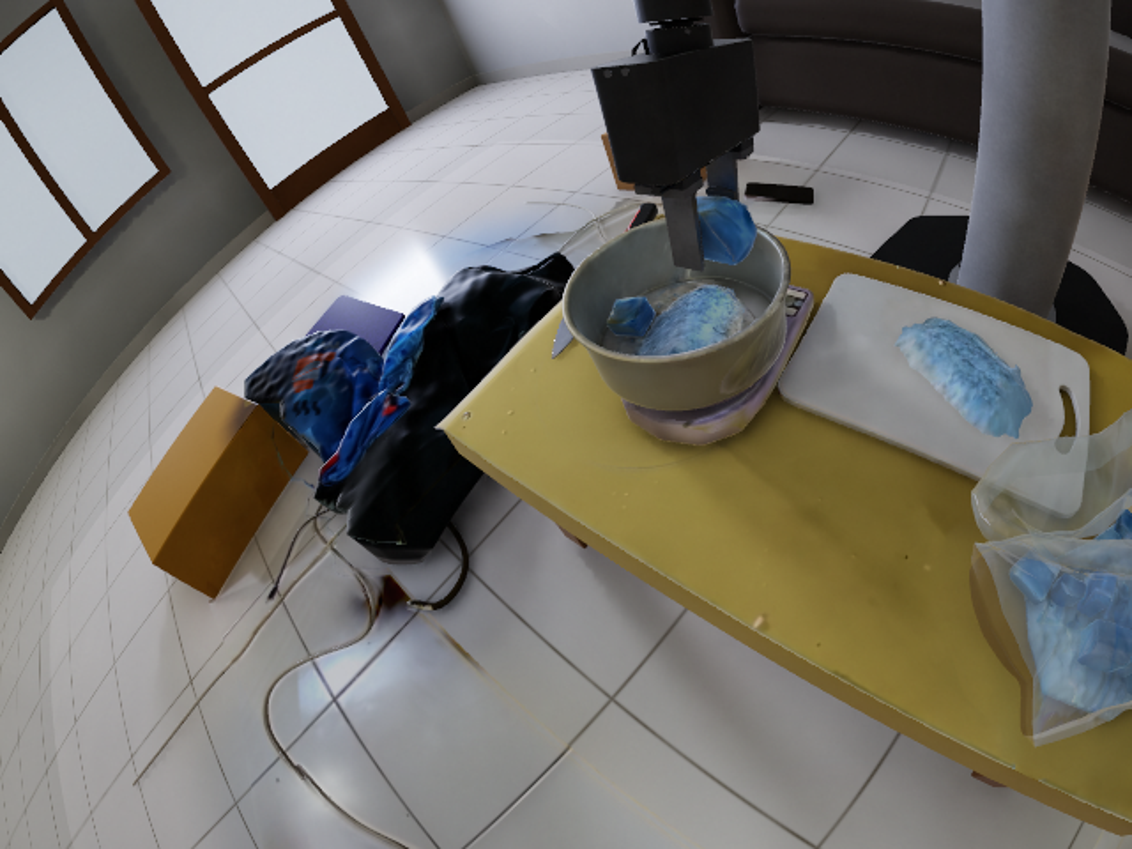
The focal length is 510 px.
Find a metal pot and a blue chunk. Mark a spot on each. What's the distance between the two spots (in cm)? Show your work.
Metal pot: pixel (611, 273), depth: about 48.1 cm
Blue chunk: pixel (642, 315), depth: about 46.6 cm
Gap in the image plane: about 5.4 cm
Depth gap = 48.1 - 46.6 = 1.5 cm
Straight-line distance = sqrt(gap in the image plane^2 + depth gap^2) = sqrt(5.4^2 + 1.5^2) = 5.6 cm
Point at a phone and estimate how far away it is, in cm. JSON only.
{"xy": [757, 190], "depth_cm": 105.5}
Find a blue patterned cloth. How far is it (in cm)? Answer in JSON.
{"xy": [367, 390], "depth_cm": 84.2}
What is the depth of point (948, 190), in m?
0.876
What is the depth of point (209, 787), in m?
0.570
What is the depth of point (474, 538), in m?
0.738
